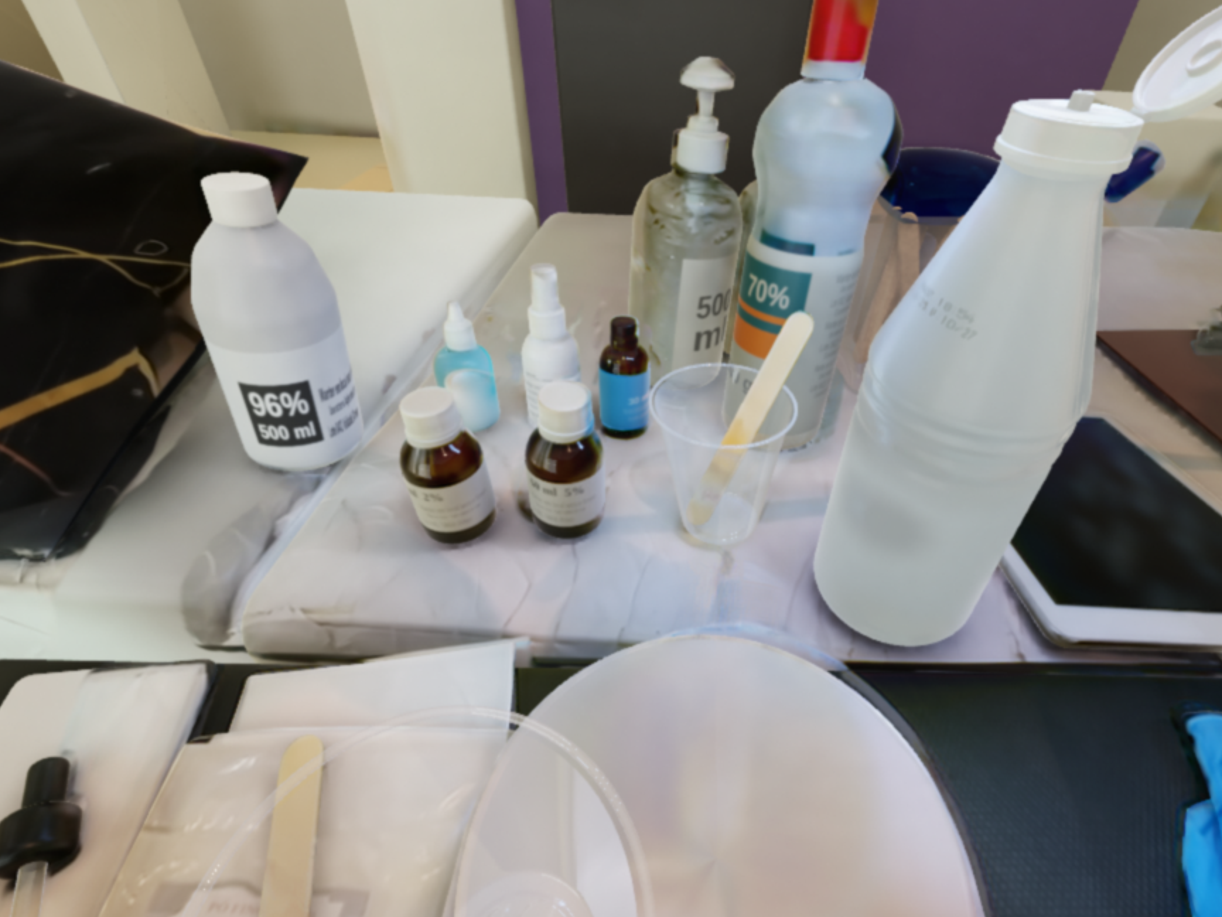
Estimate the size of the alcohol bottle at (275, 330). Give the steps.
Real size ≈ 14.5 cm
Endpoints: (237, 227), (325, 466)
Size in the image = √((325 − 237)² + (466 − 227)²) = 255 px
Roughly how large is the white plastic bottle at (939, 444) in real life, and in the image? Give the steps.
Real size ≈ 19.8 cm
Endpoints: (841, 619), (1092, 175)
Size in the image = √((1092 − 841)² + (619 − 175)²) = 510 px
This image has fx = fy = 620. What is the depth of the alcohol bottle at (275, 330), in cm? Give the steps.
Depth = focal length × real size / size in the image = 620 × 14.5 / 255 = 35.3 cm
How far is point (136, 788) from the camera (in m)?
0.220
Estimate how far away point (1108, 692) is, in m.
0.257
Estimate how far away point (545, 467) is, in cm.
31.5
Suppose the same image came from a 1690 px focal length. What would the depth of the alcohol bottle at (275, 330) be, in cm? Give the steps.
Depth = focal length × real size / size in the image = 1690 × 14.5 / 255 = 96.1 cm
